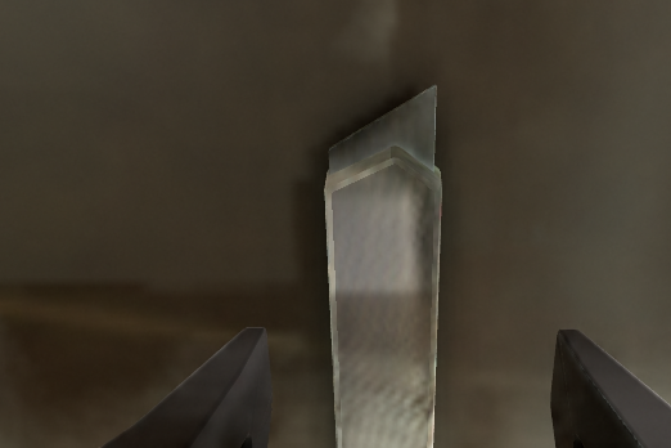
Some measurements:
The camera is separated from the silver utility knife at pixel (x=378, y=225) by 13 cm.
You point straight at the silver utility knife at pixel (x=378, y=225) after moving 1 cm left and 1 cm up.
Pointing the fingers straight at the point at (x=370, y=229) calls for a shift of 1 cm left and 1 cm up.
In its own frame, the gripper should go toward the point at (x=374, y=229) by 1 cm left and 1 cm up.
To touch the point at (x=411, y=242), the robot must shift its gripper 0 cm right, 1 cm up and 2 cm forward.
